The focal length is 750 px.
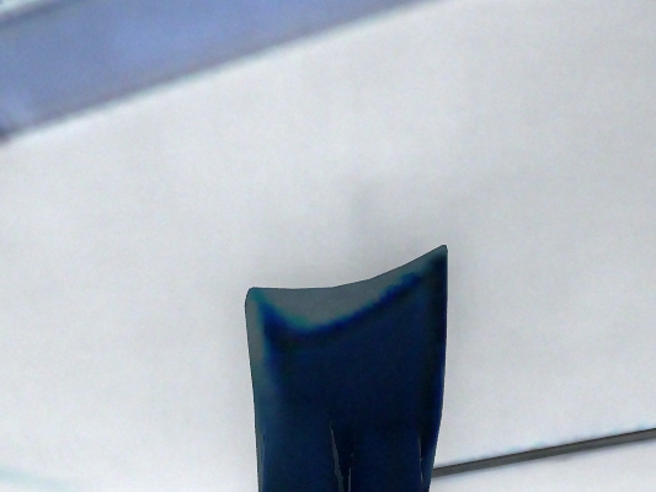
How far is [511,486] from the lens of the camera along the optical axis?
0.442 feet

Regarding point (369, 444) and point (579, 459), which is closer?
point (369, 444)

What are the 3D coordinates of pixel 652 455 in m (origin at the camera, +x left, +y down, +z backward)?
(-0.055, 0.036, -0.128)

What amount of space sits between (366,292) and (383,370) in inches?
0.40

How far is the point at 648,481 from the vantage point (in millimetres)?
132

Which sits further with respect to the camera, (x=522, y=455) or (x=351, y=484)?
(x=522, y=455)

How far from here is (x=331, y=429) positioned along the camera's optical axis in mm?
90

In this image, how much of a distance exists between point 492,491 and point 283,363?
68mm

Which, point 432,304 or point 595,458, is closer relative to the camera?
point 432,304

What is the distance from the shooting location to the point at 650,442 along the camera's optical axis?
0.414ft

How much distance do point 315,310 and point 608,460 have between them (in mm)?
74

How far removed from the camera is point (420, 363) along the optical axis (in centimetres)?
8.6

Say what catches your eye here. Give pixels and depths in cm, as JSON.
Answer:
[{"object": "dark navy strip", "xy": [363, 362], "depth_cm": 8.6}]

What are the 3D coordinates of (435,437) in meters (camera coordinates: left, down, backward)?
(-0.013, 0.023, -0.091)

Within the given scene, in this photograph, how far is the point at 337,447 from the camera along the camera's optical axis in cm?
9.2

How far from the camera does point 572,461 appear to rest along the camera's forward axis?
13.0 centimetres

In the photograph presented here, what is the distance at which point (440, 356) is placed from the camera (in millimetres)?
86
